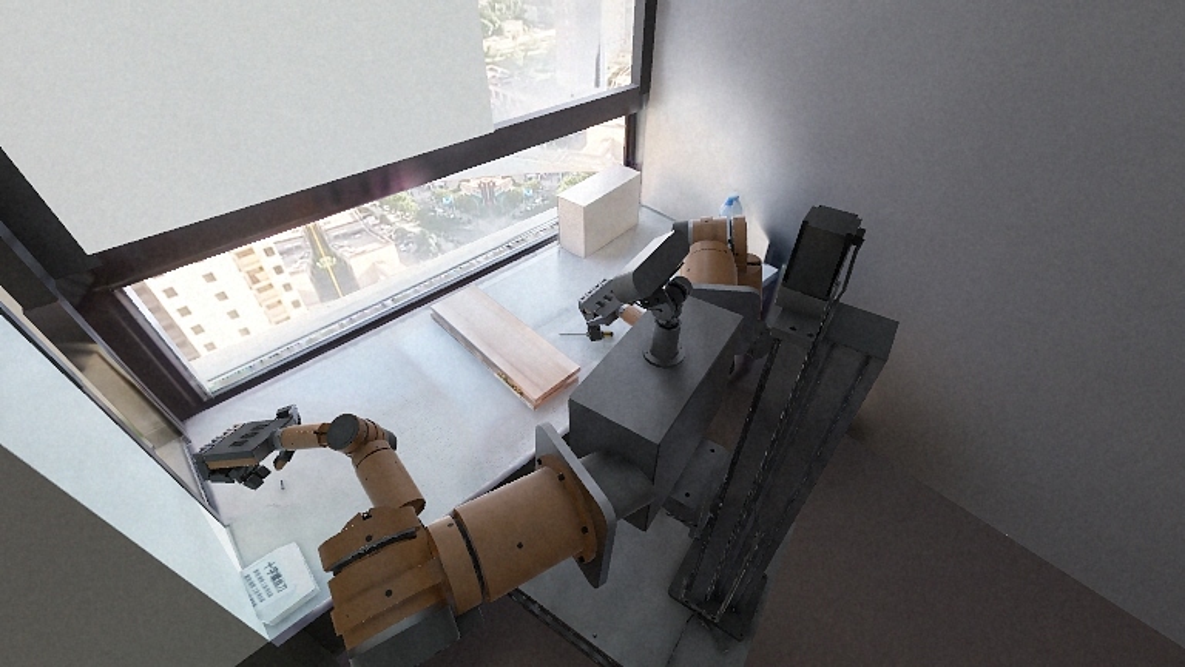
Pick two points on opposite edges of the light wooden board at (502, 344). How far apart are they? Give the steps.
Real size ≈ 18.3 cm
Endpoints: (484, 366), (522, 322)
Size in the image = sqrt((522 - 484)^2 + (366 - 322)^2) = 58 px
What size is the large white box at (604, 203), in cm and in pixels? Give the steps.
Real size ≈ 39.9 cm
Endpoints: (558, 235), (640, 180)
Size in the image = sqrt((640 - 558)^2 + (235 - 180)^2) = 99 px
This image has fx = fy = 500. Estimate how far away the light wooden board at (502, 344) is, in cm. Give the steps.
Distance = focal length * real size / size in the image = 500 * 18.3 / 58 = 157.8 cm
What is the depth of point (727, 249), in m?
1.160
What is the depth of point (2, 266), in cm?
89.3
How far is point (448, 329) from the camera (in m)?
1.590
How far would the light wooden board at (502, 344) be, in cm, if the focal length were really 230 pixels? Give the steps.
Distance = focal length * real size / size in the image = 230 * 18.3 / 58 = 72.6 cm
